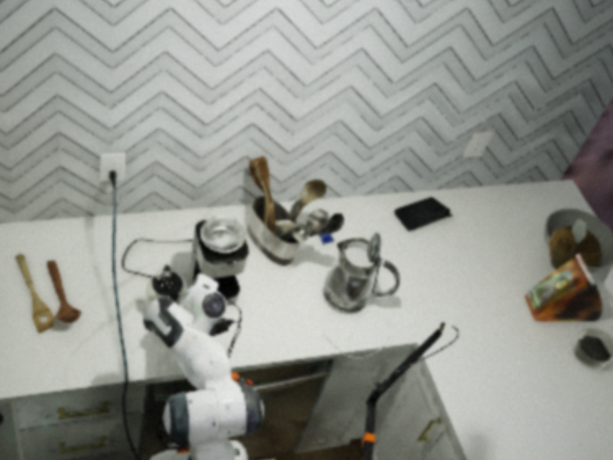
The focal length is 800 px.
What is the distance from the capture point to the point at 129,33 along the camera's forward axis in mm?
2154

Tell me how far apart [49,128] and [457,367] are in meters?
1.469

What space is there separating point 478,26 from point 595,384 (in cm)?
122.0

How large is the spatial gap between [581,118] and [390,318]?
42.06 inches

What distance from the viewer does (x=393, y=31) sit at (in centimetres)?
240.9

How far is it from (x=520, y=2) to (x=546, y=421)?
51.03 inches

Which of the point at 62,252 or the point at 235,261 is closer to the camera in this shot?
the point at 235,261

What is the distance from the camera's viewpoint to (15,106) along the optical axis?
2.243 meters

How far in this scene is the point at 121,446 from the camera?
106.43 inches

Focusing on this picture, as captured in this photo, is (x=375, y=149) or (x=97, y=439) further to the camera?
(x=375, y=149)

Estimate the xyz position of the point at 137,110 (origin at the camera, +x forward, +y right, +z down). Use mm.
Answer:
(2377, -503, -357)

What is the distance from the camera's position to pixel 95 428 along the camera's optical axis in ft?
8.366

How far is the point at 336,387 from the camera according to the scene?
2788 mm

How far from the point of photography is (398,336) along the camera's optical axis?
2637 mm

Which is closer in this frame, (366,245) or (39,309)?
(39,309)

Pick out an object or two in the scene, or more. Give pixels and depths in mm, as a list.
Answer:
- clear kettle [349,271]: 2518 mm
- drawer [28,411]: 2356 mm
- brown wooden ladle [67,315]: 2349 mm
- round wooden spoon [310,193]: 2604 mm

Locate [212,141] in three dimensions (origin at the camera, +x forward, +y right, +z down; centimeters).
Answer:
(256.6, -30.1, -28.5)

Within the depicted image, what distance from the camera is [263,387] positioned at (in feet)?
8.296
